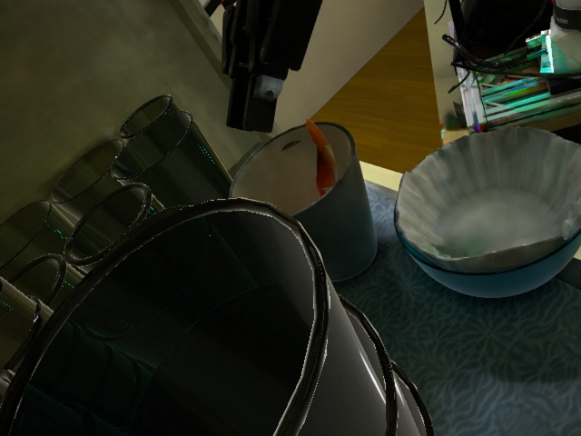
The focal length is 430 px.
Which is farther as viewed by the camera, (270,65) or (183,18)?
(183,18)

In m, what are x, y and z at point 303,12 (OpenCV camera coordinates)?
(0.008, -0.129, 0.269)

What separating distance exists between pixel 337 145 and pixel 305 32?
0.269 feet

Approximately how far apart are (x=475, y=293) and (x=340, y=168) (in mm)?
133

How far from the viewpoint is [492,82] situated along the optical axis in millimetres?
1035

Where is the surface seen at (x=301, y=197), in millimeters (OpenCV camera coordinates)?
(9, -17, 358)

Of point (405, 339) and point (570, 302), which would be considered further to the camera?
point (405, 339)

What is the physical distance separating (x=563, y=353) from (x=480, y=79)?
917 millimetres

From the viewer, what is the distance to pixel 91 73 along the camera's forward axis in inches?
16.55

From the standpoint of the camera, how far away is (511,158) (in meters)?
0.301

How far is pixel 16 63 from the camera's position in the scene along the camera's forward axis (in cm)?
38.3

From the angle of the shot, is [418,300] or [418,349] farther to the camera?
[418,300]

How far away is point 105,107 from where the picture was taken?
438mm

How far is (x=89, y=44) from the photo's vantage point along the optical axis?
412 millimetres

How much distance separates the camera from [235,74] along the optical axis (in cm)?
33.9

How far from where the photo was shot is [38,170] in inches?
16.53

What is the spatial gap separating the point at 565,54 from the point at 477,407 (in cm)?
83.1
